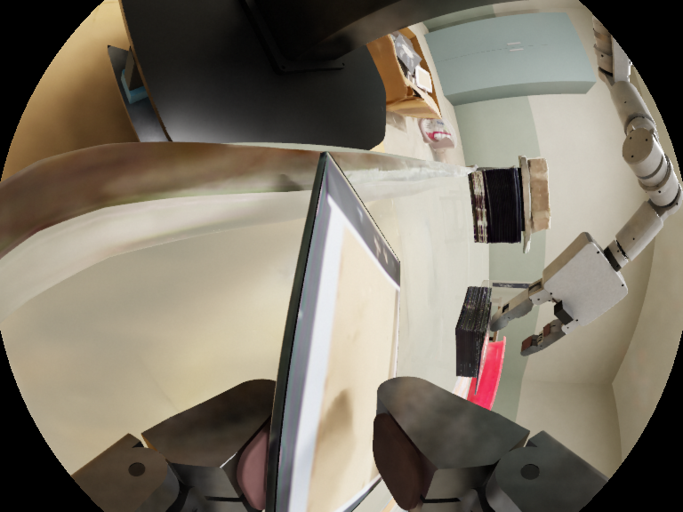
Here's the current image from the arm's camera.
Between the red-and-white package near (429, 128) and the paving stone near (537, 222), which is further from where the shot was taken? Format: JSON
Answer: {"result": "red-and-white package"}
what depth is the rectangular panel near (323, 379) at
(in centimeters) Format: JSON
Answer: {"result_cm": 7.5}
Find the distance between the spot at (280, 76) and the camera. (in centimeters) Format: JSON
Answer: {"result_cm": 26.3}
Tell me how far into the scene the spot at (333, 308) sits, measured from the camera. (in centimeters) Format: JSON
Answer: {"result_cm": 8.7}
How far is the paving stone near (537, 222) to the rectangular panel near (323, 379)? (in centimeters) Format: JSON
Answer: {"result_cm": 67.6}
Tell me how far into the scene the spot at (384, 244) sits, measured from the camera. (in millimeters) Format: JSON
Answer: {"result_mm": 156}
